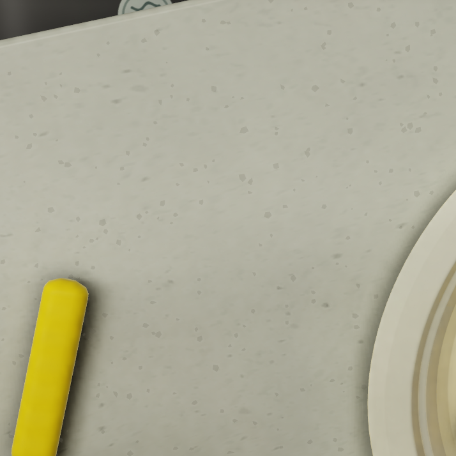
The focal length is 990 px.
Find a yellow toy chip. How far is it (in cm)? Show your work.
Pixel: (52, 372)
Edge pixels: (27, 368), (72, 377)
Span in pixels = √((72 − 27)² + (377 − 368)²) = 46 px
Physical span ≈ 1.2 cm
Distance from the camera = focal length × physical span / span in pixels = 990 × 1.2 / 46 = 25.8 cm
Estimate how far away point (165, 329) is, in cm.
28.4
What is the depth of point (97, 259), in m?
0.278
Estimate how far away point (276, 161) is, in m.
0.280
